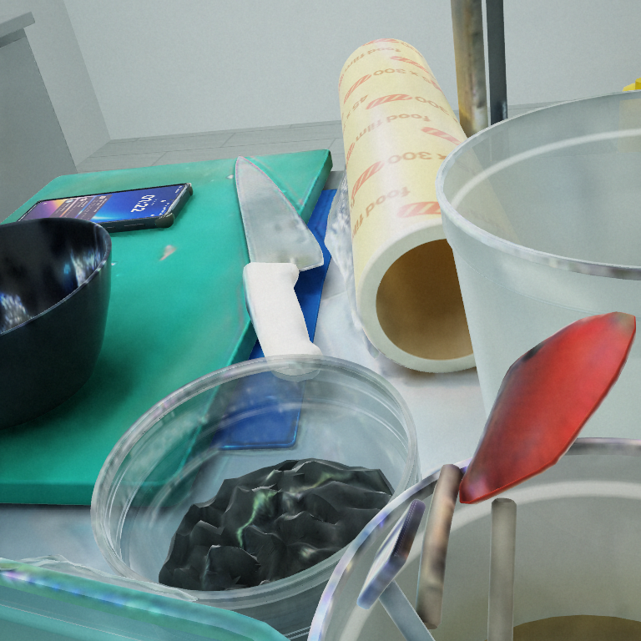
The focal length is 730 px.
Determine whether the surface at (76, 458) is located at a distance greater than 100 centimetres from the camera. No.
Determine whether the thin dark grey bar at (500, 96) is located at a distance greater than 300 centimetres from the camera. No.
Determine whether the surface at (352, 98) is located at a distance greater than 80 centimetres from the camera. No.
